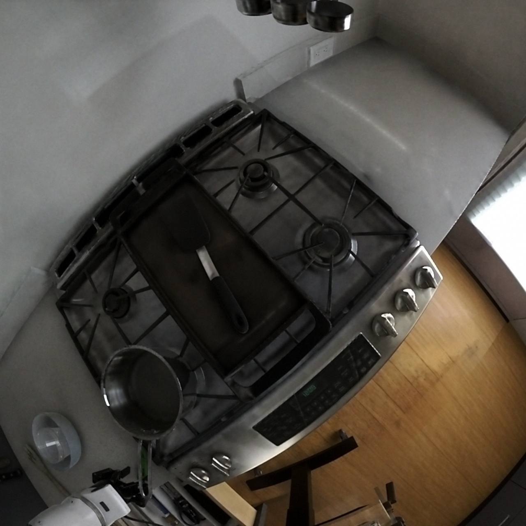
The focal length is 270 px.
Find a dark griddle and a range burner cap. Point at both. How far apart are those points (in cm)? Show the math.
Dark griddle: pixel (235, 262), depth ≈ 53.1 cm
Range burner cap: pixel (331, 242), depth ≈ 56.4 cm
Offset in the image plane ≈ 20.2 cm
Depth offset = 56.4 − 53.1 = 3.3 cm
Total distance = √(offset in the image plane² + depth offset²) = √(20.2² + 3.3²) = 20.5 cm
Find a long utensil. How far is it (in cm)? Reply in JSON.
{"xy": [38, 461], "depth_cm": 50.4}
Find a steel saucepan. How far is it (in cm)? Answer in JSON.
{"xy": [140, 372], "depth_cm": 50.6}
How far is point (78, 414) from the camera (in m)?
0.546
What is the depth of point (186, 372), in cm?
46.2
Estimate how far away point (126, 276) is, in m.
0.649
